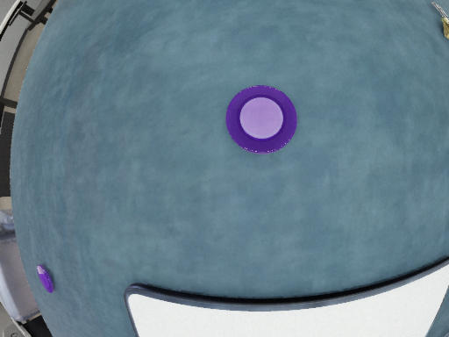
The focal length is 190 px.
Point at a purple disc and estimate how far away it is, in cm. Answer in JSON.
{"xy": [272, 117], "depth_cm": 7.5}
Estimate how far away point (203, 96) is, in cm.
8.8
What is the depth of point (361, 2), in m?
0.072
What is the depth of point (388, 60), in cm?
7.0
